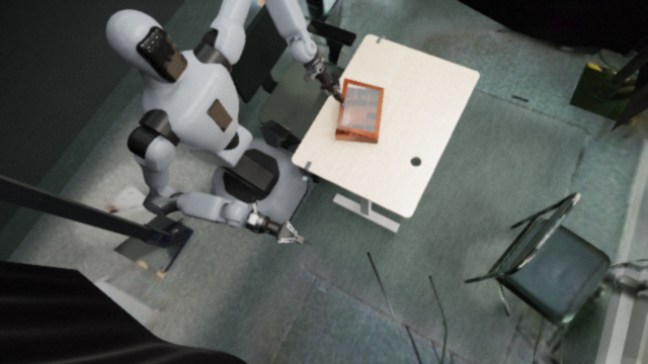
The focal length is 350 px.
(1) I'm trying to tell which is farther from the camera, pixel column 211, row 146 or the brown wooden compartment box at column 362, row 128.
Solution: brown wooden compartment box at column 362, row 128
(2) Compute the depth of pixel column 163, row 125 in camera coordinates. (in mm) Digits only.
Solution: 1089
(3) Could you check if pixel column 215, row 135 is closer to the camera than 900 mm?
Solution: no
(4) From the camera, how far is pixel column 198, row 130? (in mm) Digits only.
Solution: 1154
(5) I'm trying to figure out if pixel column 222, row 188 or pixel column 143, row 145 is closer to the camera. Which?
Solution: pixel column 143, row 145
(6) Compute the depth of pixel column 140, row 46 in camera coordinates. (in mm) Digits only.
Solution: 880
